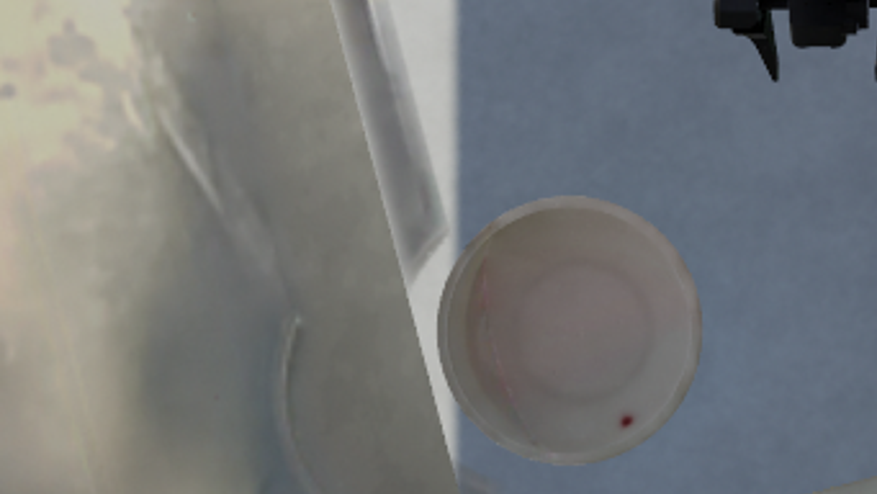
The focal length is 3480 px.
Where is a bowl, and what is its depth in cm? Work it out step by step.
Pixel: (615, 333)
Edges: (569, 196), (569, 465)
Apparent size = 465 - 196 = 269 px
True size ~ 32.9 cm
Depth = focal length * true size / apparent size = 3480 * 32.9 / 269 = 425.6 cm
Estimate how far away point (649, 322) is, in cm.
435.8
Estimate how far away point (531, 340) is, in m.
4.37
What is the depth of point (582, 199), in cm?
427.8
